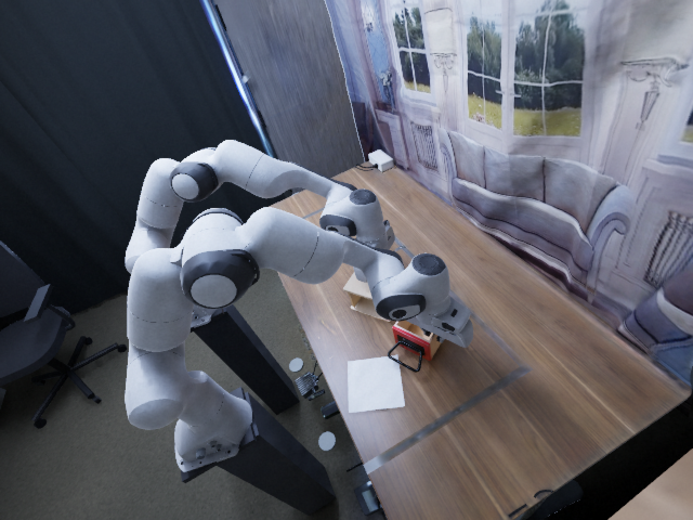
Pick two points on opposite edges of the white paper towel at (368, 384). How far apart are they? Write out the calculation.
Real span ≈ 15.0 cm
Edges: (348, 387), (401, 380)
Span in pixels = √((401 − 348)² + (387 − 380)²) = 53 px
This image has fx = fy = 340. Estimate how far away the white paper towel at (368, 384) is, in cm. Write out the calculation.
Depth = focal length × real span ÷ span in pixels = 340 × 15.0 ÷ 53 = 96.2 cm
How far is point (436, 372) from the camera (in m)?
0.95
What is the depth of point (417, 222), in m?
1.39
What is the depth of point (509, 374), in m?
0.90
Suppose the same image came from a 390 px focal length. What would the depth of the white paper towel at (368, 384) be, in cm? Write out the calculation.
Depth = focal length × real span ÷ span in pixels = 390 × 15.0 ÷ 53 = 110.4 cm
